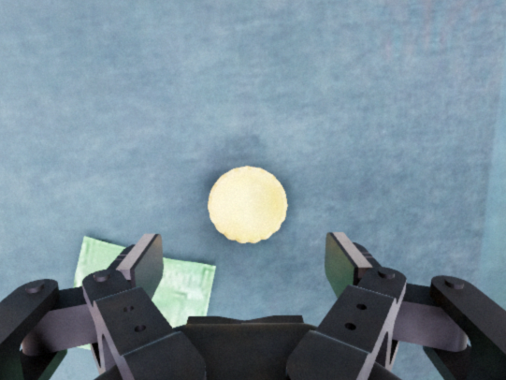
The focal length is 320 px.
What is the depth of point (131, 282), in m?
0.113
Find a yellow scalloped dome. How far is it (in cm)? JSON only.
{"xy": [262, 201], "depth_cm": 20.8}
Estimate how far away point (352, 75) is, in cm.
19.5
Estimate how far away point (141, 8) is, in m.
0.188
